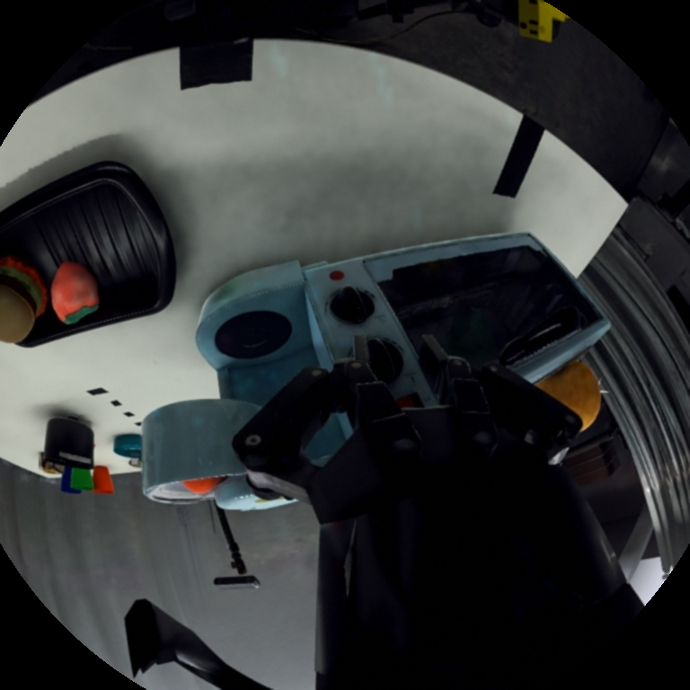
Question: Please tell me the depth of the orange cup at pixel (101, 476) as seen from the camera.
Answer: 0.514 m.

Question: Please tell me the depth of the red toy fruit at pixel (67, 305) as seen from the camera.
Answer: 0.141 m.

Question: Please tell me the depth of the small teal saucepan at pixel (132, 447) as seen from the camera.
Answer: 0.494 m.

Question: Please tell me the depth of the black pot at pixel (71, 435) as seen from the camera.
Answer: 0.288 m.

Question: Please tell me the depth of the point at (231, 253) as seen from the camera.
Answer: 0.236 m.

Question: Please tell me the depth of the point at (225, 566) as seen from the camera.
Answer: 0.746 m.

